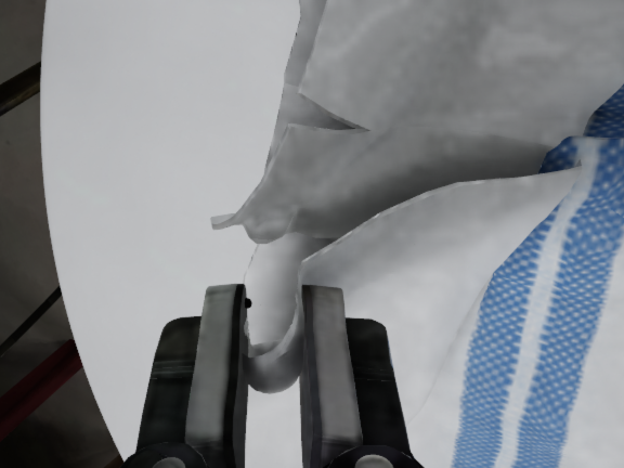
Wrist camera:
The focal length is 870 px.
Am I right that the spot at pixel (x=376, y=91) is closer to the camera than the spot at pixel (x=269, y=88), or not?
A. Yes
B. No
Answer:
A
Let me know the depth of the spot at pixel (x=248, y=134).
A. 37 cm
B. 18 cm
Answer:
A
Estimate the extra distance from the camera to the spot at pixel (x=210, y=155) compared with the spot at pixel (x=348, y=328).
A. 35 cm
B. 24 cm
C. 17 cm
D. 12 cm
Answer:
B
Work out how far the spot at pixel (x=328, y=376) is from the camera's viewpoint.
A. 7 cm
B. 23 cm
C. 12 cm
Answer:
C
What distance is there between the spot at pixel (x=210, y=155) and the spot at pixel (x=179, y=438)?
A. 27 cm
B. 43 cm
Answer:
A
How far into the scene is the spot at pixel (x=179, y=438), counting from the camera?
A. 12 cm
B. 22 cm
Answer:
A
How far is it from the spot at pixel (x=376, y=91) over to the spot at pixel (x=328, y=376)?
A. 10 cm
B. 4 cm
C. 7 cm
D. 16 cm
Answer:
B
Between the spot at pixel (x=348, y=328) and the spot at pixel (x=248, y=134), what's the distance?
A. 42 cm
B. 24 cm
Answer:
B
